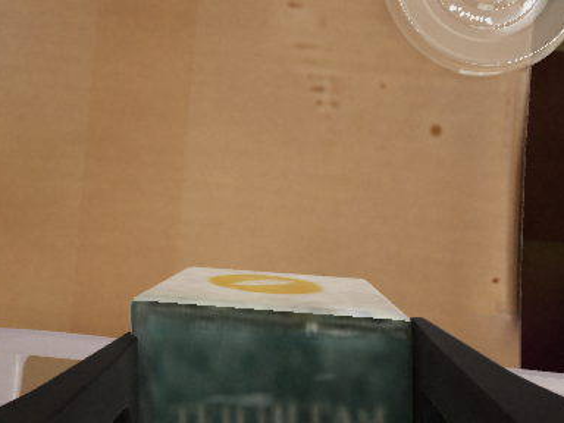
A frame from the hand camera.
Q: Give me the depth of the spot at pixel column 354, row 414. Answer in inches. Reply in plain English.
A: The distance from the camera to the spot at pixel column 354, row 414 comes out to 4.3 inches.
Q: What is the distance between the camera and the spot at pixel column 300, row 344? Answer in inches. Reply in plain English.
A: The spot at pixel column 300, row 344 lies at roughly 4.3 inches from the camera.
Q: From the spot at pixel column 80, row 366, how far is the spot at pixel column 300, row 344? Answer in inches. Reply in plain English.
A: The straight-line distance between the spot at pixel column 80, row 366 and the spot at pixel column 300, row 344 is 1.5 inches.
Q: How far back from the lens is the spot at pixel column 80, row 366? Answer in inches. Reply in plain English.
A: In this image, the depth of the spot at pixel column 80, row 366 is roughly 3.6 inches.
Q: does the camera sit more than 7.3 inches from the spot at pixel column 410, row 372
Return a boolean.
A: false
Q: How far is the spot at pixel column 555, row 85 from me, looking through this camera? Answer in inches. Reply in plain English.
A: The camera sees the spot at pixel column 555, row 85 at a depth of 22.0 inches.
Q: What's the z-distance of the spot at pixel column 232, row 373 from the camera? Answer in inches. Reply in plain English.
A: The range from the camera to the spot at pixel column 232, row 373 is 4.3 inches.
Q: What is the depth value of the spot at pixel column 389, row 379? Answer in inches. Reply in plain English.
A: Along the camera's viewing axis, the spot at pixel column 389, row 379 is 4.3 inches out.
